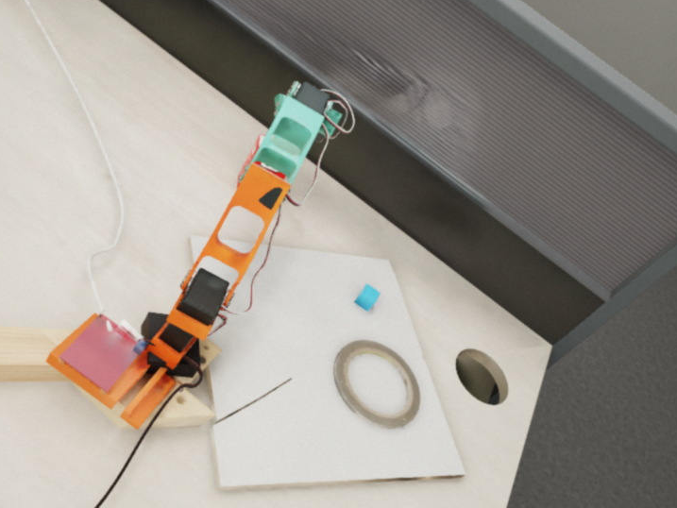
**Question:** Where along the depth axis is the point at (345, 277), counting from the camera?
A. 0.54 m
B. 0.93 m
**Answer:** B

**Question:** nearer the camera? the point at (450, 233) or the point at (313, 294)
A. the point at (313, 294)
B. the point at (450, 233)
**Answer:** A

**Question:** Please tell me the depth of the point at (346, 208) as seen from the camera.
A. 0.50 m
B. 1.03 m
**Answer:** B

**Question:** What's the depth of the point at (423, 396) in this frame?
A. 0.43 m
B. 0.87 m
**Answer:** B

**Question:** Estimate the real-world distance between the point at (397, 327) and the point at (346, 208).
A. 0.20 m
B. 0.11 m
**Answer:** A

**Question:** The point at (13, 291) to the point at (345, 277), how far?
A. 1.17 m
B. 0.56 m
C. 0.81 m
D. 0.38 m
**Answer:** D

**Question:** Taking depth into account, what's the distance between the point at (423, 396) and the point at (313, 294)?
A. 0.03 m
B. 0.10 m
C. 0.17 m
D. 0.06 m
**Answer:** C

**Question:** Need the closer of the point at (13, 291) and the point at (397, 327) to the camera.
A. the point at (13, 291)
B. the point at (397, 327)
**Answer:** A

